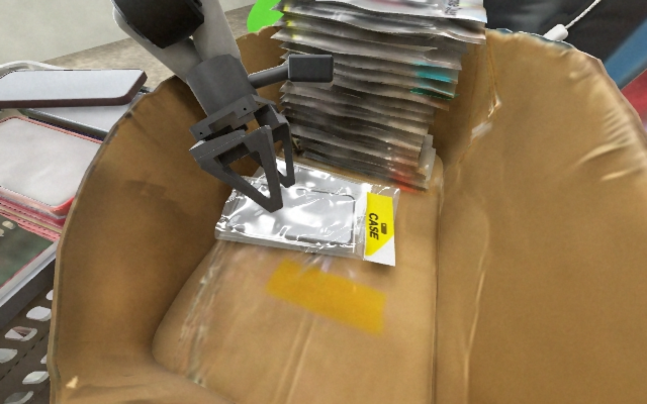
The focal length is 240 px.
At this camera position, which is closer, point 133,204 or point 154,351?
point 133,204

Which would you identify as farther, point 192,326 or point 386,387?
point 192,326

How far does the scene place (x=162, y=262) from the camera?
0.243m

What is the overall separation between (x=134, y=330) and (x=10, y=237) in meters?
0.351

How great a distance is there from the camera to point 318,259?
0.308m

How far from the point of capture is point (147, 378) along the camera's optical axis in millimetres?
195

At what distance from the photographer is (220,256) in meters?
0.306

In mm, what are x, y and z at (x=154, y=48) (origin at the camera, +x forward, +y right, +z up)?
(208, -147, 133)

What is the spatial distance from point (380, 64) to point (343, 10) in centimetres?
6.4

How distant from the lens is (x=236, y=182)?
216mm

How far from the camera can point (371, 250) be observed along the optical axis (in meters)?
0.278

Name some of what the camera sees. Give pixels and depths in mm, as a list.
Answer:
- clear package (309, 214): 300 mm
- white power cord (559, 32): 308 mm
- phone case (69, 82): 279 mm

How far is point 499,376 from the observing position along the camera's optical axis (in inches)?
6.20

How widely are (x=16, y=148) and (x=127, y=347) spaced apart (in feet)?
0.705

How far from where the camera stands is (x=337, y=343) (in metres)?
0.251

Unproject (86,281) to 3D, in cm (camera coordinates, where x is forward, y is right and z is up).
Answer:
(16.9, -16.7, -5.6)

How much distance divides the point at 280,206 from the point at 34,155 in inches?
9.11

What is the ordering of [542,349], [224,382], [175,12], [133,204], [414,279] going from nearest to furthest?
[542,349] < [175,12] < [133,204] < [224,382] < [414,279]
